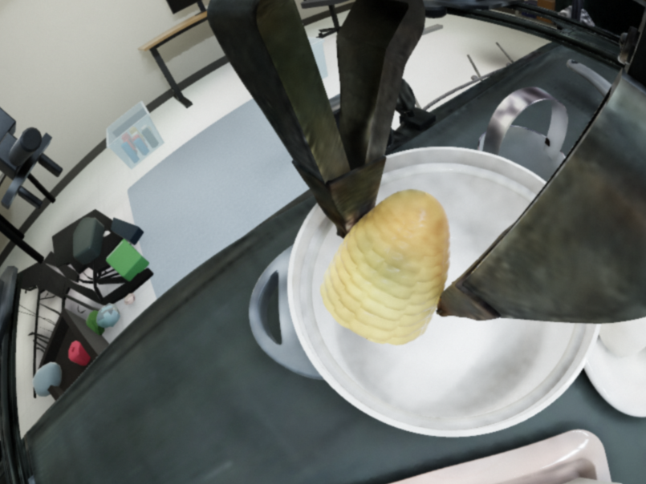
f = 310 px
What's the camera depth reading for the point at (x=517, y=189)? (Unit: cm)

11.2 cm

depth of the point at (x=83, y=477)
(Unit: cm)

12.1 cm

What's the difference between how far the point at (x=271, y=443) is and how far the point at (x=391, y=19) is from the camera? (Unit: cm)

6.0 cm

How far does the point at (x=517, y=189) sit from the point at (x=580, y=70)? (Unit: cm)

23.3 cm

